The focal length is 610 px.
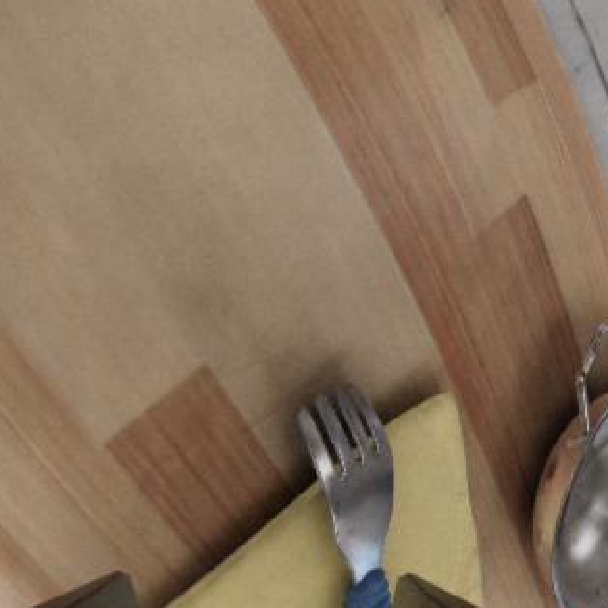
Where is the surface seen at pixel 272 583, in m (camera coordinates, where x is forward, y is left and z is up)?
(0.143, 0.008, -0.071)

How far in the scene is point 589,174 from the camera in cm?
21.2

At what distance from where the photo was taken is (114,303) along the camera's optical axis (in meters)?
0.130

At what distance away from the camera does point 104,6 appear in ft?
0.406

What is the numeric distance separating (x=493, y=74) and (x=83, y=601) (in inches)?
7.26

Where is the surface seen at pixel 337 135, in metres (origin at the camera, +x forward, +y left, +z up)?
(0.156, -0.009, 0.044)

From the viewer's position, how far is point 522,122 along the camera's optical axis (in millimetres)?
191

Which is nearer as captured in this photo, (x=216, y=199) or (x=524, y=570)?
(x=216, y=199)

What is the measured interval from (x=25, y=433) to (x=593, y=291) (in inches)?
7.81

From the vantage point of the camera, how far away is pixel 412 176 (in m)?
0.169

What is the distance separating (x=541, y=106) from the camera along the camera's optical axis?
0.643 ft

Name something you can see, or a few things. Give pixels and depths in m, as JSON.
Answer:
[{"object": "blue handled fork", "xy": [358, 493], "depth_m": 0.142}]

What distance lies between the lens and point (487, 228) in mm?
185

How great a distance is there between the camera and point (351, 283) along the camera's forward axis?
16.0 centimetres

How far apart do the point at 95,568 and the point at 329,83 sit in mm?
135

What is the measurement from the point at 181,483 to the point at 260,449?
2.2 cm

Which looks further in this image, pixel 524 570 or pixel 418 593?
pixel 524 570

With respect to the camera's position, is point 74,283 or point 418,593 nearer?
point 418,593
